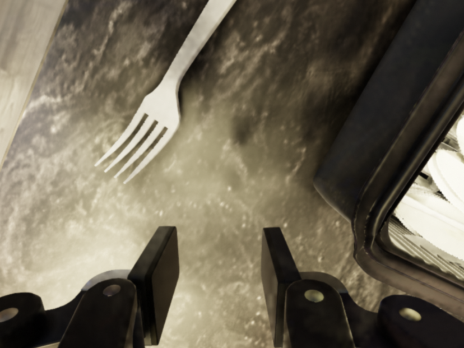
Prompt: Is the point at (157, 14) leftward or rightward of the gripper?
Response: left

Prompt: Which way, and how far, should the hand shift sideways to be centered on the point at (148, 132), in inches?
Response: 1.7 inches left

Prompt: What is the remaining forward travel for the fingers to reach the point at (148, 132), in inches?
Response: approx. 2.6 inches

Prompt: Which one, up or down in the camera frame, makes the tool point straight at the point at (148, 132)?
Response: up

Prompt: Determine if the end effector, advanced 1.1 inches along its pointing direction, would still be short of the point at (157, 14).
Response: yes

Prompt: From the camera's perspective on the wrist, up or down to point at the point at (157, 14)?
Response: up

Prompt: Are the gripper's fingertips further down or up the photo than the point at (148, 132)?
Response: down

